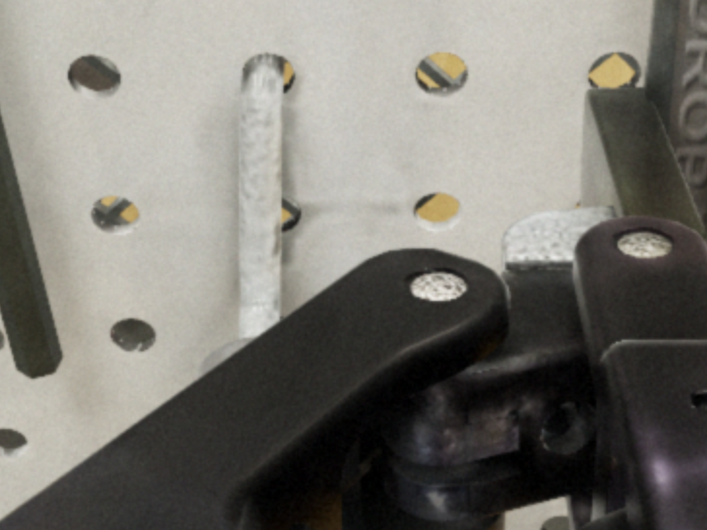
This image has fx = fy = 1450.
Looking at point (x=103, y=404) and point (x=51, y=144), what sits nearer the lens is point (x=51, y=144).
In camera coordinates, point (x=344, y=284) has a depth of 0.121 m.
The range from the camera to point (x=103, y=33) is 0.208 m.
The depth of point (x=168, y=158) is 0.222 m.
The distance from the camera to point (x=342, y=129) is 0.218 m.
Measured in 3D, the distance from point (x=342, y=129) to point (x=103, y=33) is 0.038 m.
